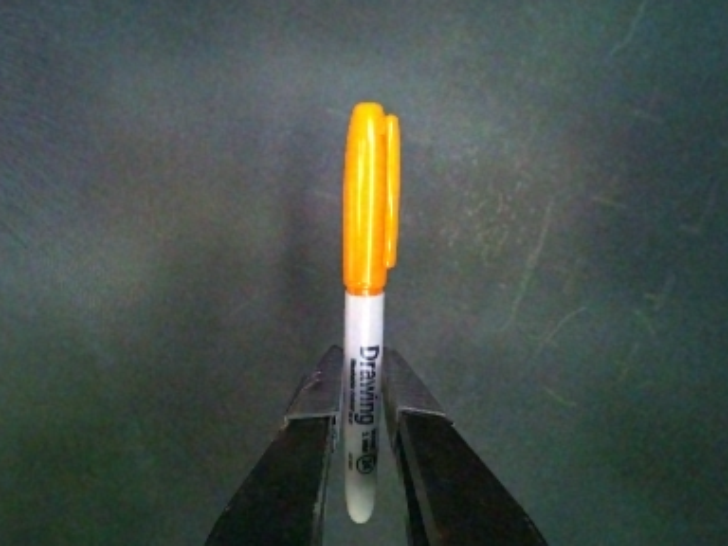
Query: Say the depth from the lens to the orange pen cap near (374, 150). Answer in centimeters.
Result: 10 cm or so.
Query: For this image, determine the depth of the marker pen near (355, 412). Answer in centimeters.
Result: I'd estimate 12 cm.
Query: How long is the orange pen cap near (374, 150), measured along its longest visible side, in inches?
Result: My estimate is 2 in.
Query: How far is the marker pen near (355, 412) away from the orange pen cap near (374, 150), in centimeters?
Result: It's about 8 cm.
